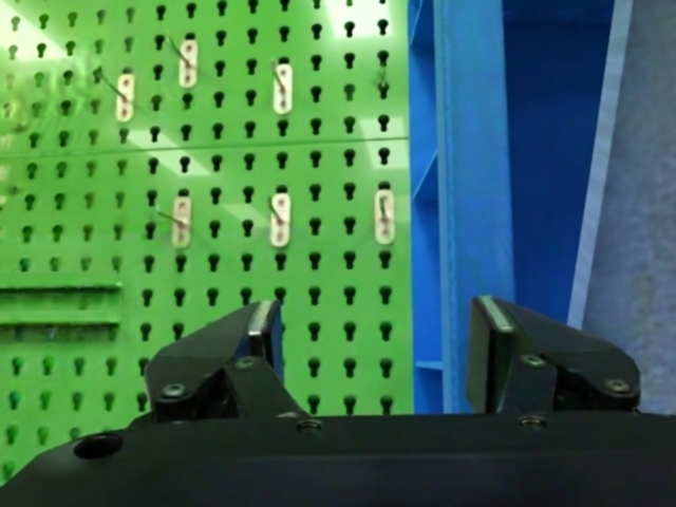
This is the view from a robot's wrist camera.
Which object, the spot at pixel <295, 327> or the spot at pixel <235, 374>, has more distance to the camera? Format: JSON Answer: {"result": "spot at pixel <295, 327>"}
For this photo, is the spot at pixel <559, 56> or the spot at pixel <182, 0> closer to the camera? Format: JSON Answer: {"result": "spot at pixel <559, 56>"}
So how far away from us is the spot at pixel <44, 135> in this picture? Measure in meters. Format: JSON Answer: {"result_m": 1.000}
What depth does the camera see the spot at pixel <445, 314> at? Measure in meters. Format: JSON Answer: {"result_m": 0.203}
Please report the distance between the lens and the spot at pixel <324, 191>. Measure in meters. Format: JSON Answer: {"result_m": 0.921}
